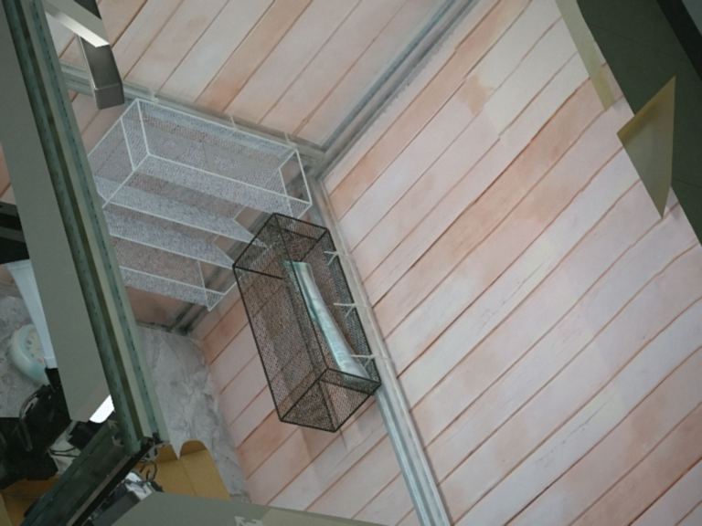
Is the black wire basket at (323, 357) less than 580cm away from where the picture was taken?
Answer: yes
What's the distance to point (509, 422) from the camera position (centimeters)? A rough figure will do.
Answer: 309
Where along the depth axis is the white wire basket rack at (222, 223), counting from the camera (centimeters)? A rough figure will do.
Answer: 348
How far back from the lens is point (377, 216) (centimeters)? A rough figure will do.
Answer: 342
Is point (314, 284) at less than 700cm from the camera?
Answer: yes
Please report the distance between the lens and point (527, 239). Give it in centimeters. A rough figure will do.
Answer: 315
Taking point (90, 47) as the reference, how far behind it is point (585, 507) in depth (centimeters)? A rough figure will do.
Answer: 58
